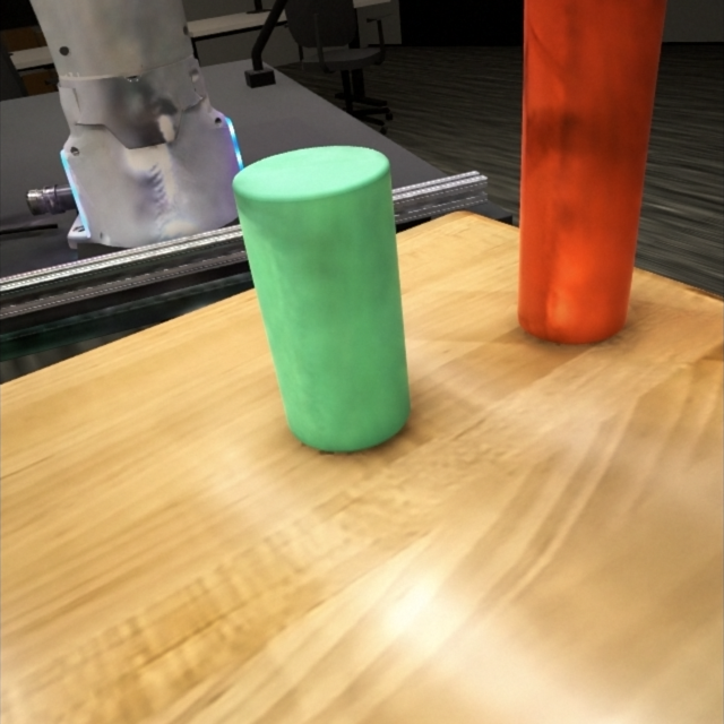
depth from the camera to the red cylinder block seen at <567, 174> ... 7.3 inches.
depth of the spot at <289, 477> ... 7.0 inches.
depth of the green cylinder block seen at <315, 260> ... 5.9 inches.
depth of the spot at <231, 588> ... 5.8 inches.
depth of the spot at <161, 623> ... 5.6 inches.
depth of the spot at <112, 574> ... 6.1 inches.
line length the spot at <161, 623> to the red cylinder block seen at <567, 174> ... 6.2 inches.
